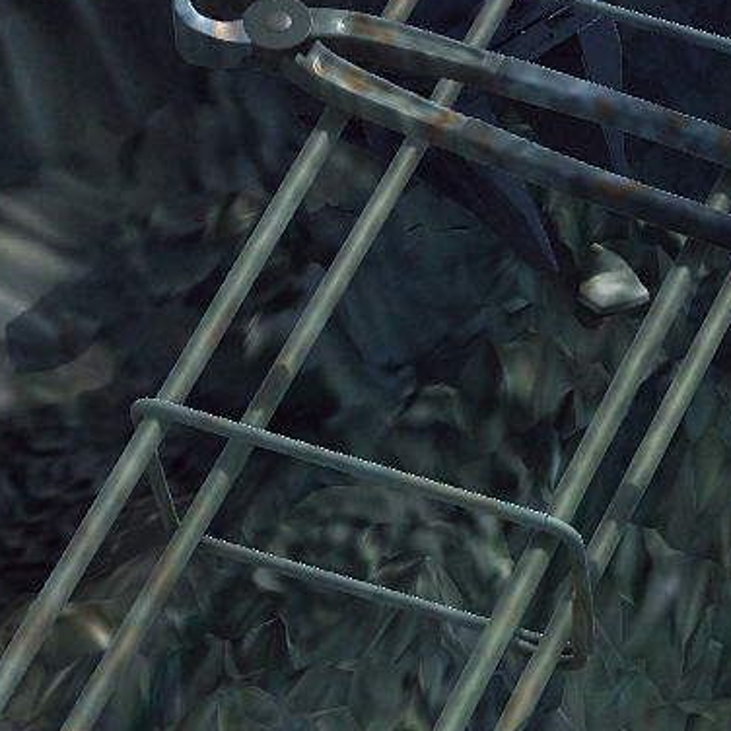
What depth would a depth sensor at the camera report for the spot at x=607, y=341? About 154 centimeters from the camera.
Report the depth value at the small angular grey-white chunk seen at x=599, y=286. About 155 centimeters from the camera.
Would you say the spot at x=80, y=570 lies more than 77 centimeters from where the camera is? Yes.
Can you estimate how far the spot at x=718, y=364 is from the small angular grey-white chunk seen at x=599, y=286? roughly 6 centimeters
I want to know how far the spot at x=426, y=208 is from the camera. 159 centimeters from the camera.
please estimate depth for the spot at x=78, y=313 It's about 162 centimeters away.
The spot at x=539, y=339 — depth? Looks like 153 centimeters.
Please report the distance between the lens and the spot at x=718, y=364. 153 centimeters or so.
